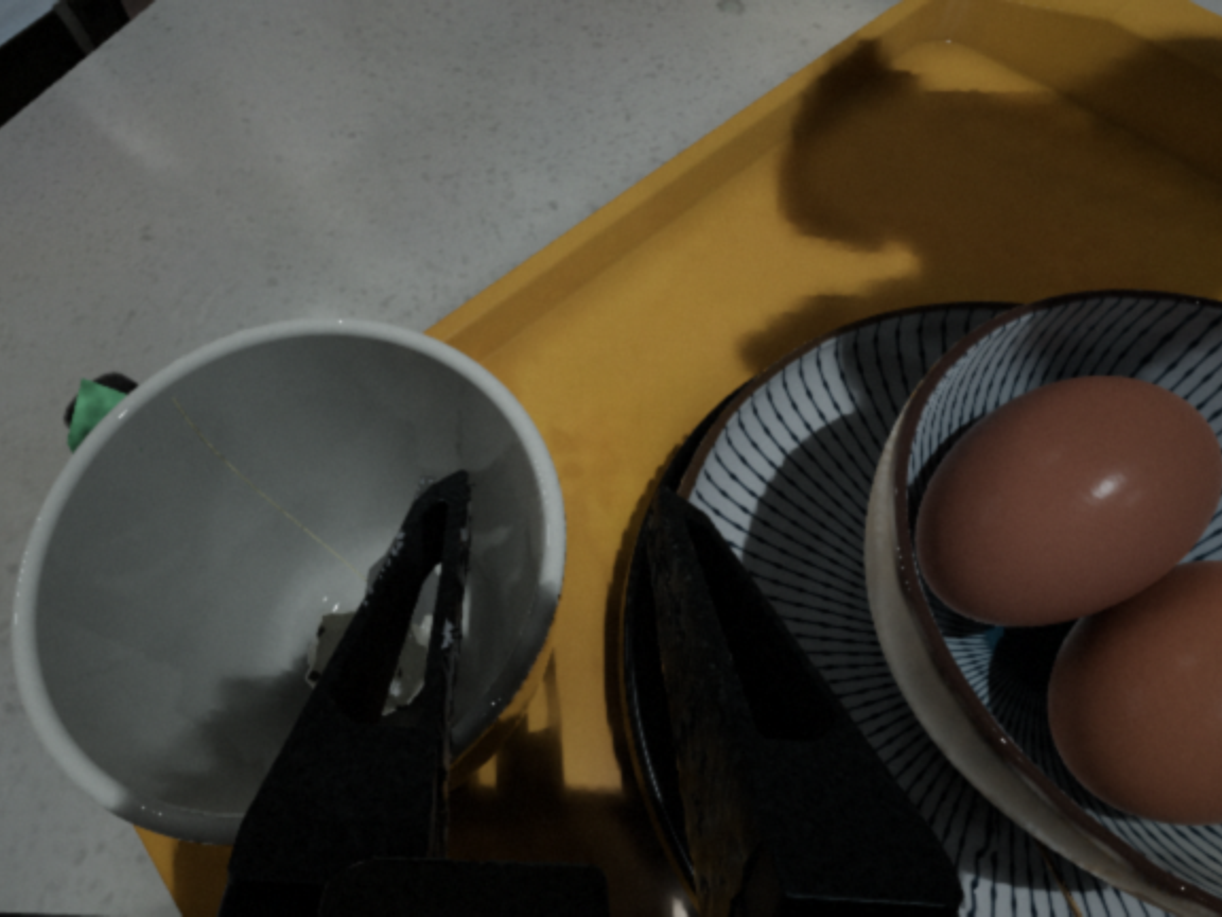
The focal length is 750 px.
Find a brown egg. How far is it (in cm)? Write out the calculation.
Location: (993, 508)
Edge pixels: (1015, 397), (1118, 602)
Span in pixels = sqrt((1118 - 1015)**2 + (602 - 397)**2) = 229 px
True span ~ 4.3 cm
Depth = focal length * true span / span in pixels = 750 * 4.3 / 229 = 14.1 cm
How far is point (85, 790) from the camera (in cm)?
10.6
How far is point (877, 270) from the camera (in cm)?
25.9
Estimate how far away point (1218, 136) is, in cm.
26.3
